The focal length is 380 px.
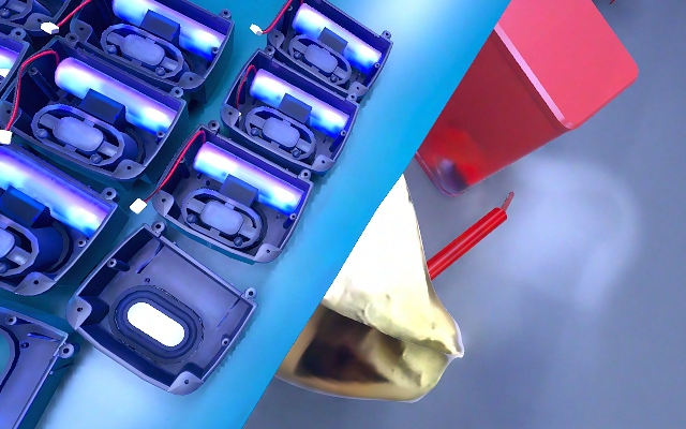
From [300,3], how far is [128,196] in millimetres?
174

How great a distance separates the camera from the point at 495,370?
1089 millimetres

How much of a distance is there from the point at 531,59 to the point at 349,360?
26.68 inches

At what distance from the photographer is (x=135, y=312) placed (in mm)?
207

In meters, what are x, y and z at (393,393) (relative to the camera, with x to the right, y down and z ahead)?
(0.084, 0.296, 0.630)

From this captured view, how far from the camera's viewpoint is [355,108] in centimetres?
25.2

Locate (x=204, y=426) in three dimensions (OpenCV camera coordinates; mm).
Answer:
(-77, 118, 212)

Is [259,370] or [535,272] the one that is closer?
[259,370]

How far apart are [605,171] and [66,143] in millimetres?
1630

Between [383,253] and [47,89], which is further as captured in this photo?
[383,253]

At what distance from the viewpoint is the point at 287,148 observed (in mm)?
234

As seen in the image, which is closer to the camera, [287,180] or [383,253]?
[287,180]

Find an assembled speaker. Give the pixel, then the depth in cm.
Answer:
(296, 113), 24.2 cm

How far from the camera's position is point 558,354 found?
1.16 meters

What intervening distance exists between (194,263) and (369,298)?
1.364 feet

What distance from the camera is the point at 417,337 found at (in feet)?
2.00

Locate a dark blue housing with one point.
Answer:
(115, 275)

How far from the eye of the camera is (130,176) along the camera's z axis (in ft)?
0.66

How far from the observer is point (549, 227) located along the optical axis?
1.26 m
